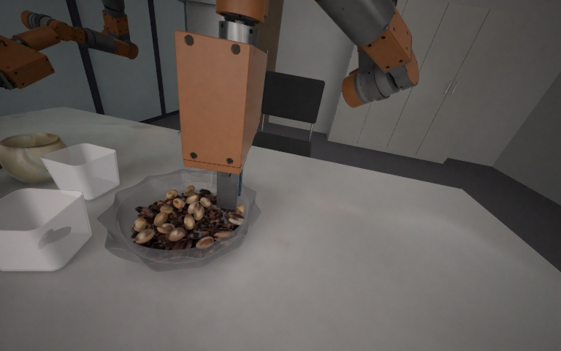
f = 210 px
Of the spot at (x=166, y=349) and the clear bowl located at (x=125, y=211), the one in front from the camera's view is the spot at (x=166, y=349).
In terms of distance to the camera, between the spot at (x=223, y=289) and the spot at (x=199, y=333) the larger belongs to the spot at (x=223, y=289).
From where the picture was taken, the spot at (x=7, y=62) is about 43.3 centimeters away.
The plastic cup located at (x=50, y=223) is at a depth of 19.7 centimeters.
